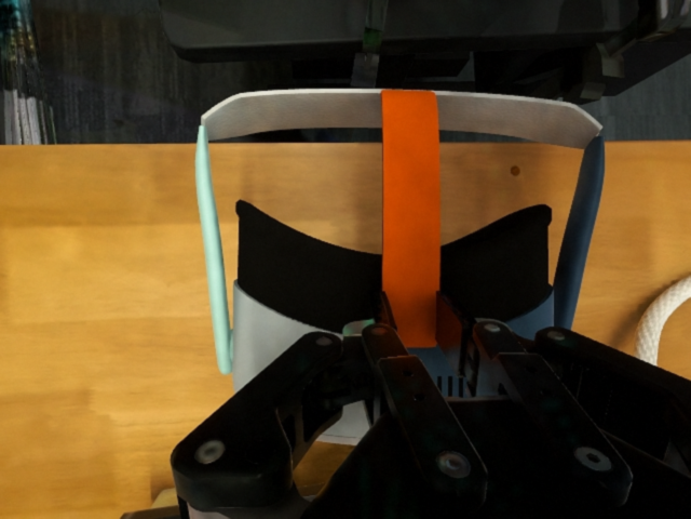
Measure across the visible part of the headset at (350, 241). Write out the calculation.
Real size ≈ 19.0 cm
Edge pixels: (203, 239), (589, 246)
Size in the image = √((589 - 203)² + (246 - 239)²) = 386 px
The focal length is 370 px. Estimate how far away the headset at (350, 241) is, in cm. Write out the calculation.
Depth = focal length × real size / size in the image = 370 × 19.0 / 386 = 18.2 cm
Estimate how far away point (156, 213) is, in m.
0.308
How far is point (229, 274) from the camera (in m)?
0.312
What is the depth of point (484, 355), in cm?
11.2
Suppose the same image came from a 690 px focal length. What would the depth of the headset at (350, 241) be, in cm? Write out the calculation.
Depth = focal length × real size / size in the image = 690 × 19.0 / 386 = 34.0 cm
